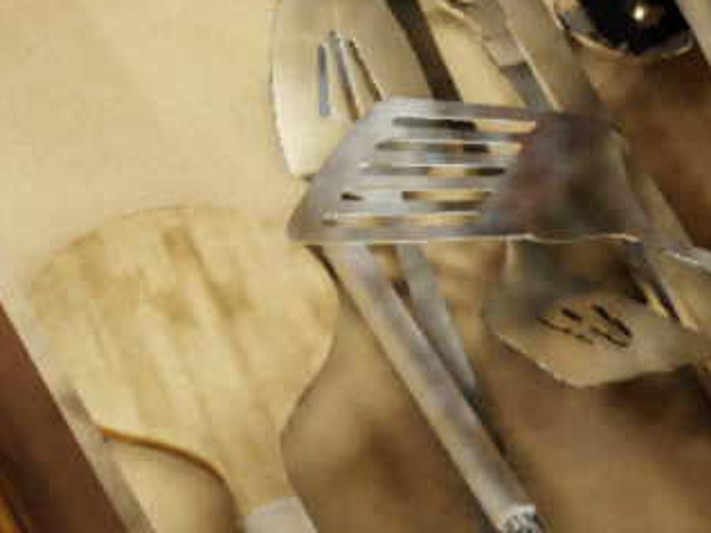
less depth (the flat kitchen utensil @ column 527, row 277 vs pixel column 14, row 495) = pixel column 14, row 495
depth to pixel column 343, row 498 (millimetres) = 482
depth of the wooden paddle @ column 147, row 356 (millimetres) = 506
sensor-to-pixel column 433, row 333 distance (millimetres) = 516
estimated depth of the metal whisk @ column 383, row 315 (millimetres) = 512
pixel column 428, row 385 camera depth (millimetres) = 492
